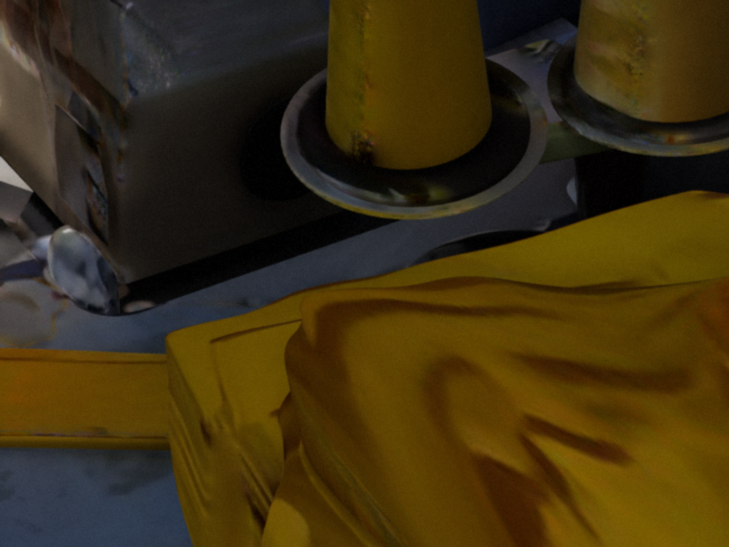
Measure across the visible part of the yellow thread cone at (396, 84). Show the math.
Actual span: about 7.0 cm
Edge pixels: (326, 84), (487, 84)
Apparent span = 487 - 326 = 161 px
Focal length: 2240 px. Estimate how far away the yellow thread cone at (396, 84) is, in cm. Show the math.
Distance = focal length * actual span / apparent span = 2240 * 7.0 / 161 = 97.4 cm
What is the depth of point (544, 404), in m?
0.798
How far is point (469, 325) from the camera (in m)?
0.826
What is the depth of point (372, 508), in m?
0.792
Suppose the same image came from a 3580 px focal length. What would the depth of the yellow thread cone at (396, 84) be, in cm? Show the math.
Distance = focal length * actual span / apparent span = 3580 * 7.0 / 161 = 155.7 cm
